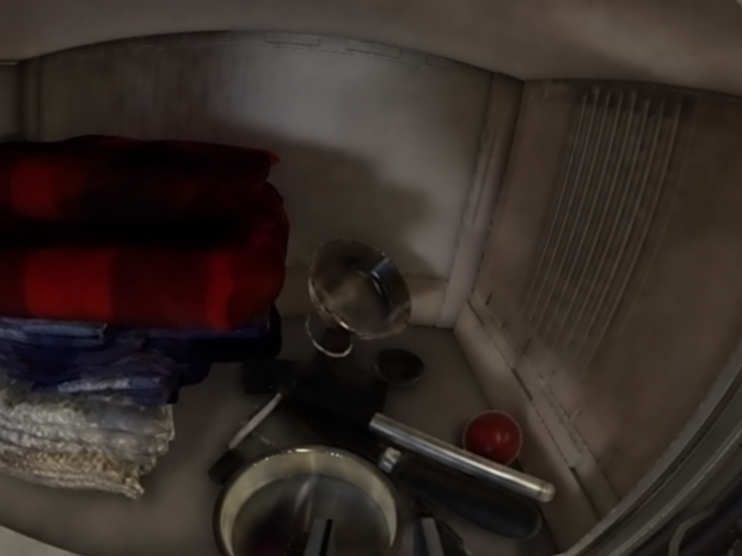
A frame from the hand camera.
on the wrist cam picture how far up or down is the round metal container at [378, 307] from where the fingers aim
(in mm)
Up by 97 millimetres.

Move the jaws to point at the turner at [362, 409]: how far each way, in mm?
Left by 5 millimetres, up by 28 millimetres.

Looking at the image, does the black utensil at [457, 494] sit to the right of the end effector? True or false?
True.

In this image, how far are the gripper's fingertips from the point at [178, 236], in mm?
147 millimetres.

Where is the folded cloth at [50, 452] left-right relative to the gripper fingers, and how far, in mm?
Left by 161 millimetres.

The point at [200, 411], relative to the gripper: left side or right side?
Left.

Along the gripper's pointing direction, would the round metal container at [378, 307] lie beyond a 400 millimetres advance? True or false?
False.

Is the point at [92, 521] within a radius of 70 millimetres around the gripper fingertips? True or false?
False.

